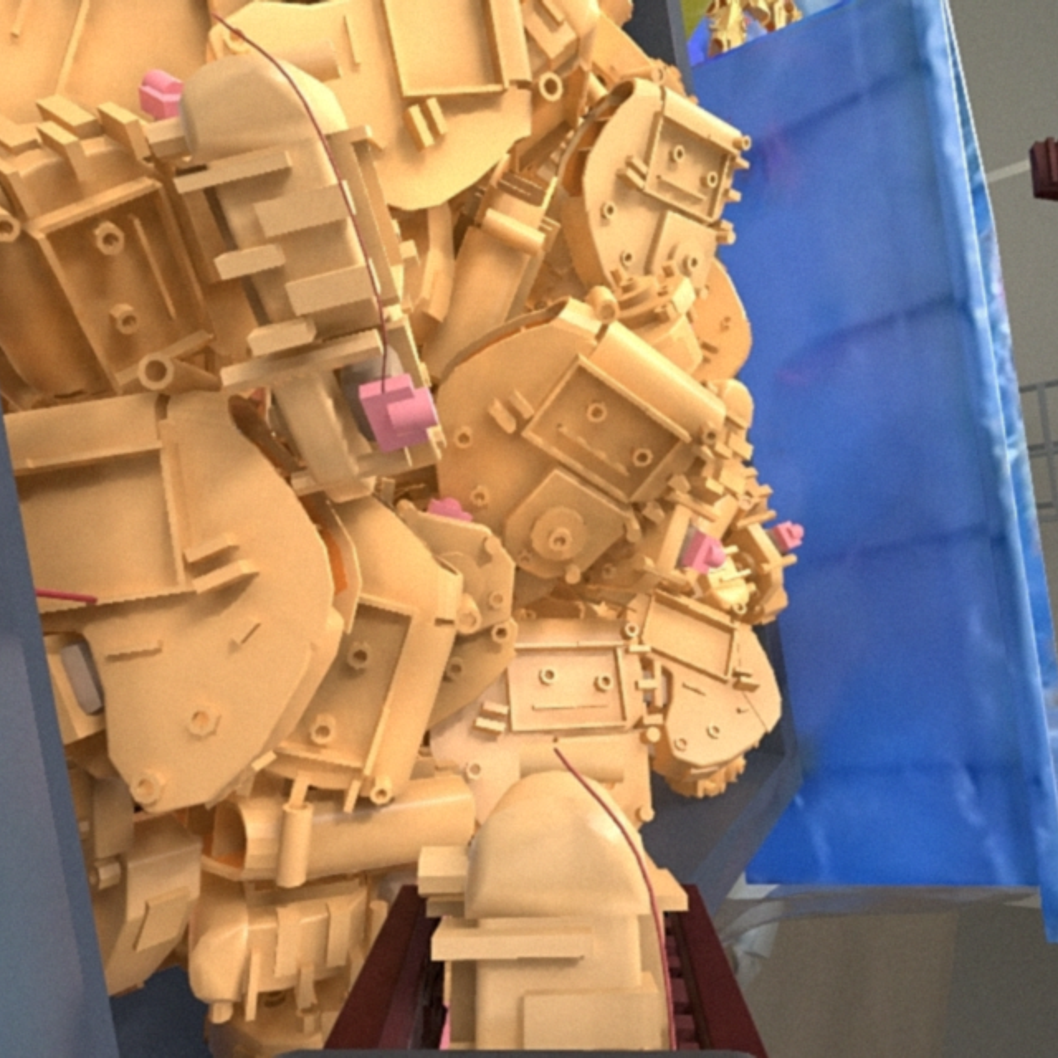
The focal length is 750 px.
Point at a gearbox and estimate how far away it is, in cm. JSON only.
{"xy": [548, 445], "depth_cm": 21.6}
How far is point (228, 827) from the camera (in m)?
0.187
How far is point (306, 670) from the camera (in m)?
0.140
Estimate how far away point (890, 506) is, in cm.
41.4
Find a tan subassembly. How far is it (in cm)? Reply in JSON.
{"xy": [536, 979], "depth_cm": 7.7}
